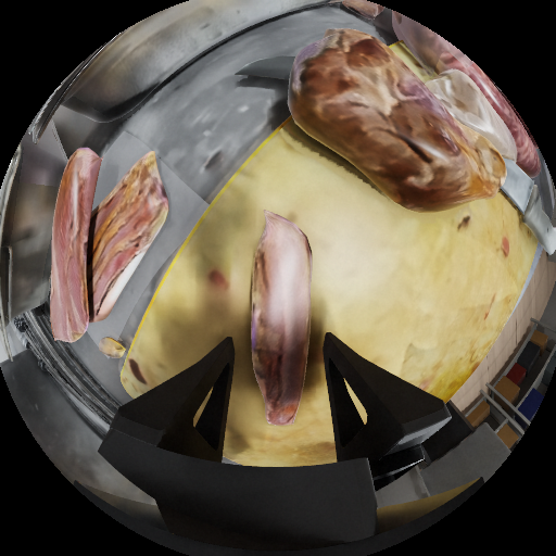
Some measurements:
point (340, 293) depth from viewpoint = 115 millimeters
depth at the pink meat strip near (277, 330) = 106 millimeters
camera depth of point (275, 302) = 105 millimeters
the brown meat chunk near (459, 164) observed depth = 55 millimeters
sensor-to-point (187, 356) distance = 128 millimeters
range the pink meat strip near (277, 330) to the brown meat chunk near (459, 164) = 128 millimeters
